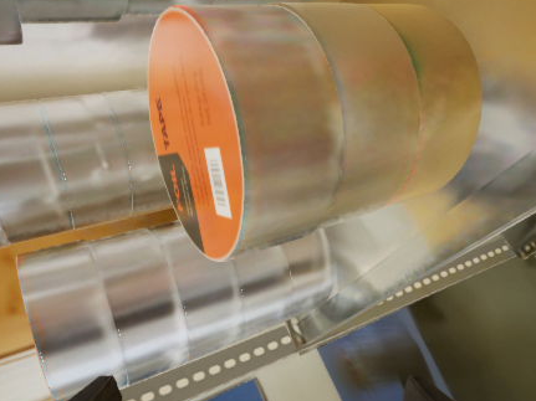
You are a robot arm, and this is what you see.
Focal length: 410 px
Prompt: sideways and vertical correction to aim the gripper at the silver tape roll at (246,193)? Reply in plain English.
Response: The offset is 0.7 cm left and 4.6 cm up.

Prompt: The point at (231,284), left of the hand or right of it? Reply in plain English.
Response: Confirmed: left.

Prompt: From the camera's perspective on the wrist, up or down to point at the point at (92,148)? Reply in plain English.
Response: It's up.

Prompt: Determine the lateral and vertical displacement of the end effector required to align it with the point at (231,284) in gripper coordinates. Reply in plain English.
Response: To center the point at (231,284) on the tool axis, the gripper moves 2.8 cm left and 8.4 cm down.

